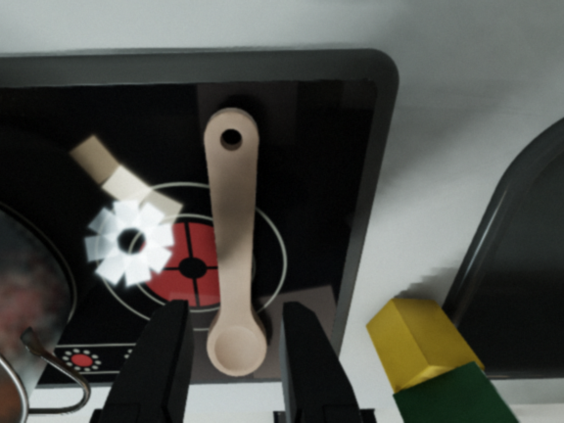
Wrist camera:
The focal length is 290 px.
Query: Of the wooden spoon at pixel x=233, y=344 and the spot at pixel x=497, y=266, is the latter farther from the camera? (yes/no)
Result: Yes.
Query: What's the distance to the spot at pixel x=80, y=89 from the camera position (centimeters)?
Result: About 9.3 cm.
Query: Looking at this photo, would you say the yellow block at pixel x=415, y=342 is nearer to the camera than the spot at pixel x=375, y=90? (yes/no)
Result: No.
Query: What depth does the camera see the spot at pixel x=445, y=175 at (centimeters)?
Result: About 13.3 cm.
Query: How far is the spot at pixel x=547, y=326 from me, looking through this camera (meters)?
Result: About 0.235 m.
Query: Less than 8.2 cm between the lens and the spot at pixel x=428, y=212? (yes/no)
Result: No.
